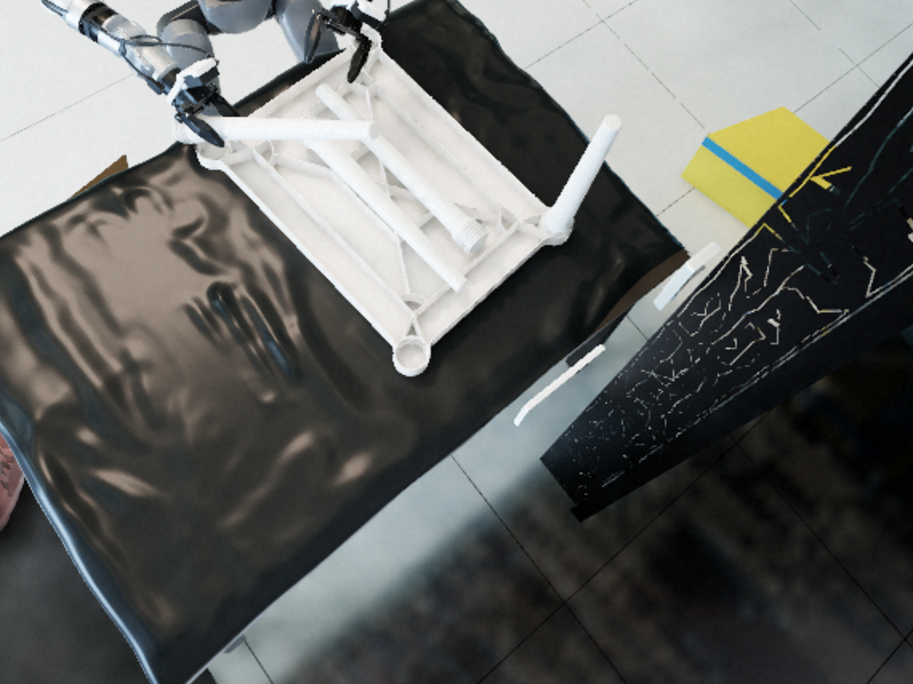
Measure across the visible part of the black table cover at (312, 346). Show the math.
Physical size ≈ 73.4 cm
Edge pixels: (147, 158), (424, 475)
Apparent size = sqrt((424 - 147)^2 + (475 - 158)^2) = 421 px
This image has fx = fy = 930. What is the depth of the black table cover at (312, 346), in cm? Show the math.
Distance from the camera = focal length * physical size / apparent size = 930 * 73.4 / 421 = 162.1 cm
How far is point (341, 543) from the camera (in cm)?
142.9
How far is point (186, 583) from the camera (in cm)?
136.4
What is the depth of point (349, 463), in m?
1.475
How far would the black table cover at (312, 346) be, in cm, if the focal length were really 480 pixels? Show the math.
Distance from the camera = focal length * physical size / apparent size = 480 * 73.4 / 421 = 83.7 cm
